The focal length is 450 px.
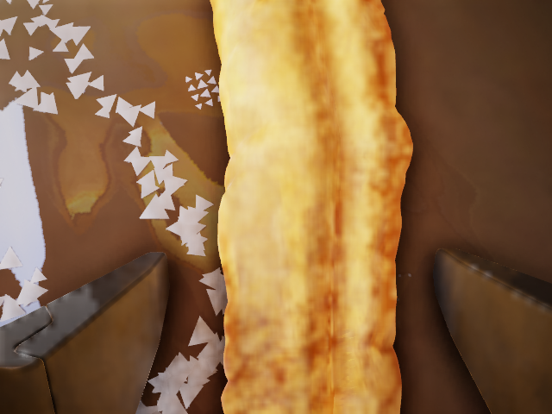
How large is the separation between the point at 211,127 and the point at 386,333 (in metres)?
0.068

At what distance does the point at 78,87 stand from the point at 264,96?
58mm

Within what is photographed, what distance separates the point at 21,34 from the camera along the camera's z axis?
0.129 metres

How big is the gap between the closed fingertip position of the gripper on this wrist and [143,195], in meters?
0.044

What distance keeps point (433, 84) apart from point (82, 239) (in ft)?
0.333

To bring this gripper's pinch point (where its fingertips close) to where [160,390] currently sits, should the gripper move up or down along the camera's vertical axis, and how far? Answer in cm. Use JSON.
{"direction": "down", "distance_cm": 2.6}

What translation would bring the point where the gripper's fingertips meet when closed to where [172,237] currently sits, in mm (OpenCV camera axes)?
(-32, -8, 3)

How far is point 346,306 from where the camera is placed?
0.096m

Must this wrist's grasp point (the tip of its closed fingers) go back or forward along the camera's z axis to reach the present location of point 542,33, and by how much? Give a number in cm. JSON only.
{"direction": "forward", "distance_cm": 1.8}

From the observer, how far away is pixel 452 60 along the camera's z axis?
0.416 feet

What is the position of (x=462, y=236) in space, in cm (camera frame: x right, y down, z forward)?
(4.7, 0.7, 11.3)

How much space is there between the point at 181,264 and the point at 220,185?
0.022 m

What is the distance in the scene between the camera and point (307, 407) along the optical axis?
8.8 cm

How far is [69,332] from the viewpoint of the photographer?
6.4cm

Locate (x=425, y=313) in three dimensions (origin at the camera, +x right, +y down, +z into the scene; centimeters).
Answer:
(3.6, 2.5, 10.8)

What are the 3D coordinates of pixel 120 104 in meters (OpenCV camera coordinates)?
(-0.042, -0.027, 0.121)

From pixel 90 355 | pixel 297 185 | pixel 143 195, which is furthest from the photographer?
pixel 143 195

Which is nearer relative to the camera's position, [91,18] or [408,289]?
[408,289]

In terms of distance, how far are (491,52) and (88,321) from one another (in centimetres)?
12.3

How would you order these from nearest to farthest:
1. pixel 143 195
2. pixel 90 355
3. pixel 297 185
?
pixel 90 355 → pixel 297 185 → pixel 143 195

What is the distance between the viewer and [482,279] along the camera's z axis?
8.8 centimetres

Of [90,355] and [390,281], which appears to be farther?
[390,281]

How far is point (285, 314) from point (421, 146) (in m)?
0.060

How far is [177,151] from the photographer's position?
0.391 ft

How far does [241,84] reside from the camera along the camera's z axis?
4.05 inches

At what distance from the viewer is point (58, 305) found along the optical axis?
0.074 metres

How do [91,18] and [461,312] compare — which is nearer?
[461,312]
